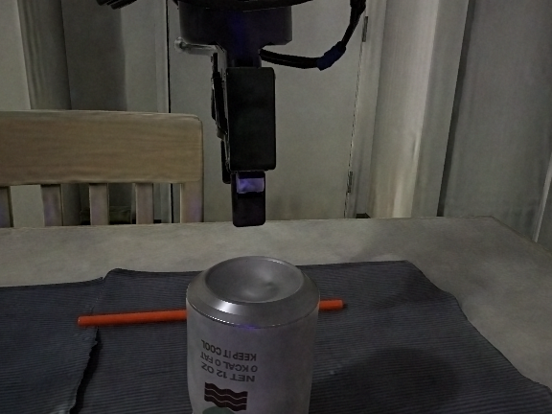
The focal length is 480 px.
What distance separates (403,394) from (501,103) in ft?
6.559

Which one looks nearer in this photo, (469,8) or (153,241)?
(153,241)

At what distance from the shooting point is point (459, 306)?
1.491 ft

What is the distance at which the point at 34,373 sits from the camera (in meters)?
0.348

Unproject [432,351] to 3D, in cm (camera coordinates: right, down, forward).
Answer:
(13.0, 11.9, 39.1)

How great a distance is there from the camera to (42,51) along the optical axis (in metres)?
1.799

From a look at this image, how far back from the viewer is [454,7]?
71.04 inches

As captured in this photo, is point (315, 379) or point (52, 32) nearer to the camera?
point (315, 379)

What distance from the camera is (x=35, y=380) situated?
0.340 meters

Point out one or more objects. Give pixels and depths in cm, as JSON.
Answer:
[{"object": "straw", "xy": [169, 314], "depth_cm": 41.4}, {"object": "can", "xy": [251, 295], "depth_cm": 23.9}, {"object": "chair", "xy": [45, 139], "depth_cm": 65.6}]

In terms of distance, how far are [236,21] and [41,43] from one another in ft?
5.859

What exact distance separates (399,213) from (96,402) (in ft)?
6.535

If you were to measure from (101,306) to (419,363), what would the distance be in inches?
10.85

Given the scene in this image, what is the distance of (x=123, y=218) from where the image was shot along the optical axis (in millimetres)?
2225

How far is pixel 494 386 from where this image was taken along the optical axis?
35.0 centimetres

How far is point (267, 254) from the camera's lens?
1.830 ft

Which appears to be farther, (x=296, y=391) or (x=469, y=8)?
(x=469, y=8)

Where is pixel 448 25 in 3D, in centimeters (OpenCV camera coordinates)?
(66.5, -70.1, 182.3)
